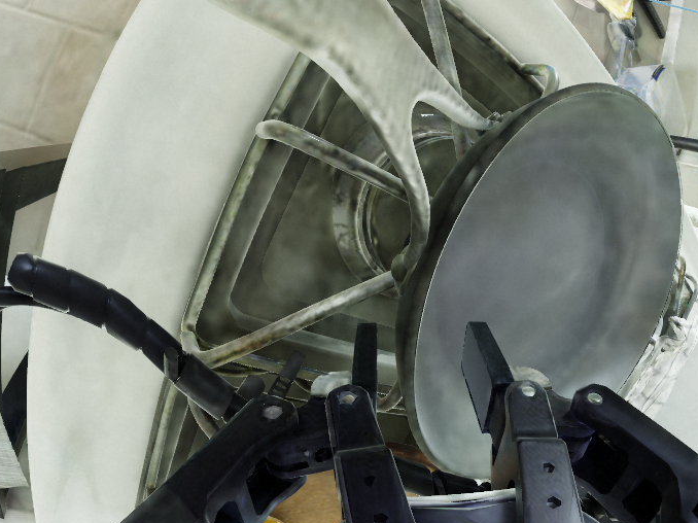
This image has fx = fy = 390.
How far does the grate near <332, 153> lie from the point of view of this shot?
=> Estimated at 13.5 centimetres.
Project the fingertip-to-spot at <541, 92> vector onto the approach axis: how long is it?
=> Around 10.8 centimetres to go.
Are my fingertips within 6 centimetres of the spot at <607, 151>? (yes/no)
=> No.
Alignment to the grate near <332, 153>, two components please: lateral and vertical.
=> Needs 3.2 centimetres to the left and 6.7 centimetres up to point at the grate near <332, 153>.
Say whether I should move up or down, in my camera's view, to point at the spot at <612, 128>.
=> Up, in its own frame.
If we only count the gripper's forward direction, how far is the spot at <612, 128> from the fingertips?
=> Approx. 5.7 centimetres.
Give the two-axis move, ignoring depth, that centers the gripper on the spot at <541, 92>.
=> The offset is 8.4 centimetres to the right and 10.2 centimetres up.
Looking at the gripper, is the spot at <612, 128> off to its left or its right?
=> Hmm, right.
